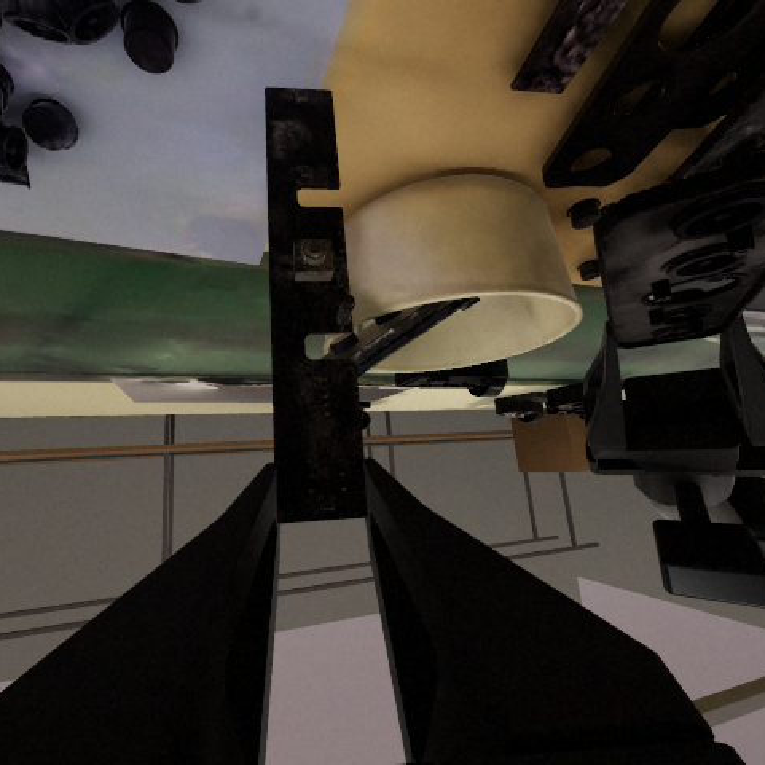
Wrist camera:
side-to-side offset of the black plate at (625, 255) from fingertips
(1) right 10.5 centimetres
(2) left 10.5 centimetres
(1)
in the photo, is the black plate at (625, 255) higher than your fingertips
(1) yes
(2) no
(1)
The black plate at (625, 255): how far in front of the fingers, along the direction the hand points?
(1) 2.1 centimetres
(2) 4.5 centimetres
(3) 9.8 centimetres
(2)
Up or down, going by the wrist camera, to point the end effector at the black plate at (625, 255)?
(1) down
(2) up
(2)
